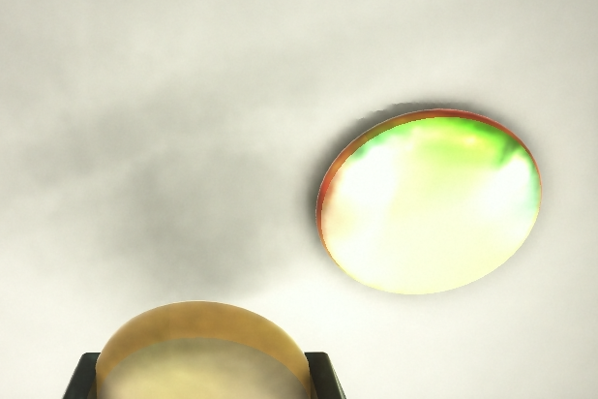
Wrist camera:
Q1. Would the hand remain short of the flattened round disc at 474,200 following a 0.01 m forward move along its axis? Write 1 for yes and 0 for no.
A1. 1

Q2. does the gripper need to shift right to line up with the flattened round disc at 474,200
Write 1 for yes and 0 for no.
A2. 1

